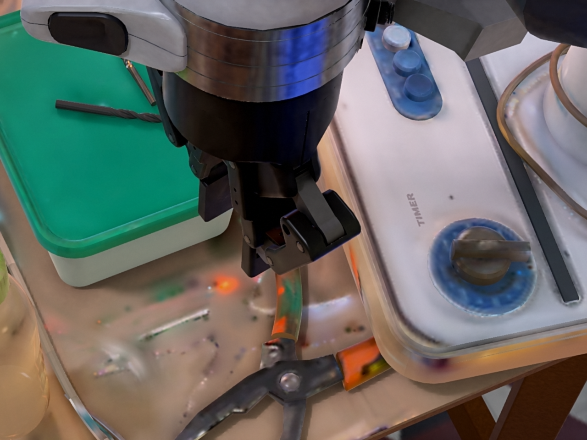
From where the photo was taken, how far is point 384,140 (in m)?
0.867

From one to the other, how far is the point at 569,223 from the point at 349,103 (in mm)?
146

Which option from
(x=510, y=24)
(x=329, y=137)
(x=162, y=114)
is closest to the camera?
(x=510, y=24)

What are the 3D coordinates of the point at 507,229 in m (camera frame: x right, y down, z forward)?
(0.122, 0.005, 0.845)

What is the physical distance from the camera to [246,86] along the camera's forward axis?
1.817 ft

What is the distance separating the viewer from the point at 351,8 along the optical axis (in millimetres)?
538

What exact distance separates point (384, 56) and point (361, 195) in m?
0.101

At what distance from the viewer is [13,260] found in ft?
2.839

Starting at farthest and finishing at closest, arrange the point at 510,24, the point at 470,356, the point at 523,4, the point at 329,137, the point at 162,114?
the point at 329,137 → the point at 470,356 → the point at 162,114 → the point at 510,24 → the point at 523,4

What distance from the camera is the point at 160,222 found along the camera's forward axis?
814mm

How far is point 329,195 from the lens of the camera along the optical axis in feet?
2.105

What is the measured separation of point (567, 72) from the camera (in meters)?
0.862

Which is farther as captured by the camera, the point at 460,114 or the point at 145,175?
the point at 460,114

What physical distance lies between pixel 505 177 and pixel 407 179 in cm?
5.8

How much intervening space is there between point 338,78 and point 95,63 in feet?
1.005

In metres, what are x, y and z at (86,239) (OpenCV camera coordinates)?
(-0.112, 0.011, 0.804)

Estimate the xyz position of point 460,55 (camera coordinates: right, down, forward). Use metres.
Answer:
(0.067, -0.066, 0.595)

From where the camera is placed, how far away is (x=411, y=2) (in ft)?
1.936

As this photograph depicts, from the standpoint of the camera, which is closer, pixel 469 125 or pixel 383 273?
pixel 383 273

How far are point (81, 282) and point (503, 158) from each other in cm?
25.6

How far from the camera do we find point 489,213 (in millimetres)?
850

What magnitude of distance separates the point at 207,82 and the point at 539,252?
338mm

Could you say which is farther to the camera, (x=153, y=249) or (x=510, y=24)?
(x=153, y=249)
